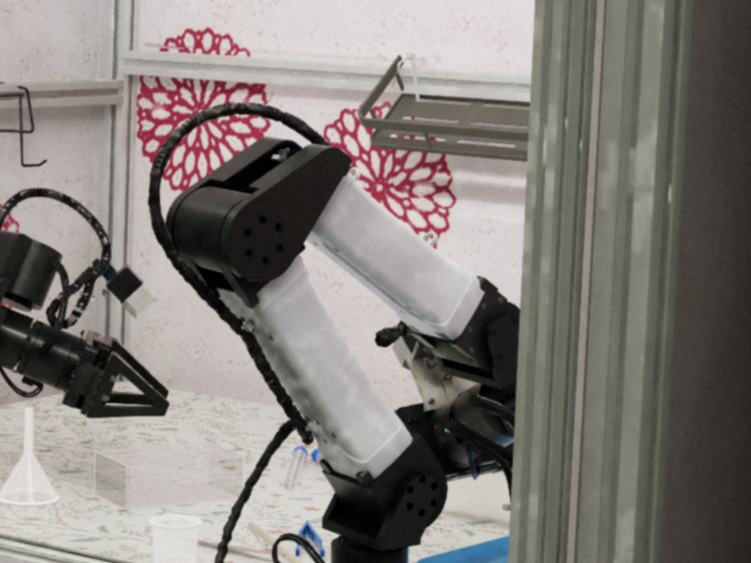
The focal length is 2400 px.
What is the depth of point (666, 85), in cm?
144.3
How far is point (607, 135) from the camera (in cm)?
146.1
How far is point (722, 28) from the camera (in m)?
1.59
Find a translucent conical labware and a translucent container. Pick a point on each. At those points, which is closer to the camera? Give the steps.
Translucent conical labware: pixel (23, 483), depth ≈ 234.9 cm
Translucent container: pixel (177, 552), depth ≈ 205.6 cm
Comparison: 205.6 < 234.9
Closer to the camera: translucent container
